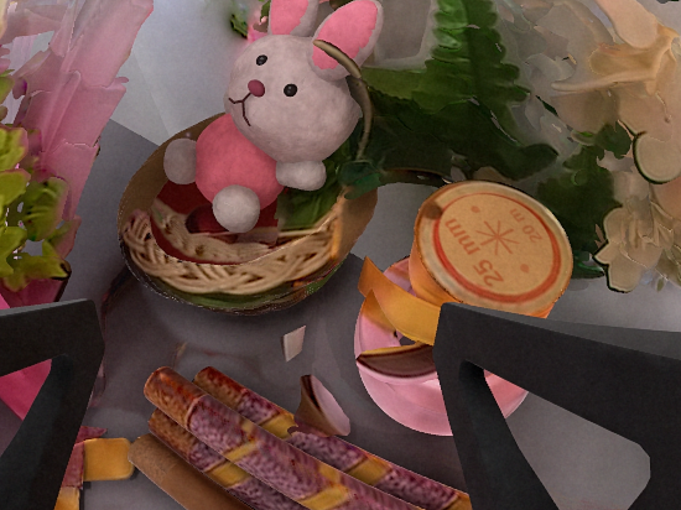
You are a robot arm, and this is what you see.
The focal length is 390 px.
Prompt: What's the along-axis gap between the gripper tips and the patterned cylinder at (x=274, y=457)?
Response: Estimated 2.3 cm.

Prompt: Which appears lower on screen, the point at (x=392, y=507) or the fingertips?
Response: In the picture, the point at (x=392, y=507) appears lower than the fingertips.

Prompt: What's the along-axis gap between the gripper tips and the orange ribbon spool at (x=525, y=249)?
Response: Estimated 4.3 cm.

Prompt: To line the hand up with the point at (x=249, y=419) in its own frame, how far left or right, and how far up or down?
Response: It's 1.1 cm left and 7.4 cm down.

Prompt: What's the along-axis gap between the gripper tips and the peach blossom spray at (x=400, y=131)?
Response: Estimated 12.4 cm.

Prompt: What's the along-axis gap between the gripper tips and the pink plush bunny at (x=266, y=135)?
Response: Estimated 10.0 cm.

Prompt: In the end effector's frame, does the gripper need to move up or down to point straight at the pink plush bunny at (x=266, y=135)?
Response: Move the gripper up.

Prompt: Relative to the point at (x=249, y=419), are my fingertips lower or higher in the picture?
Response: In the picture, the fingertips appear higher than the point at (x=249, y=419).

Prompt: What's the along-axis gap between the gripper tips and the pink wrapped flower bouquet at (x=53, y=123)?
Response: Estimated 6.0 cm.

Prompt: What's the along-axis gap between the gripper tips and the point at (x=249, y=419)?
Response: Estimated 4.7 cm.

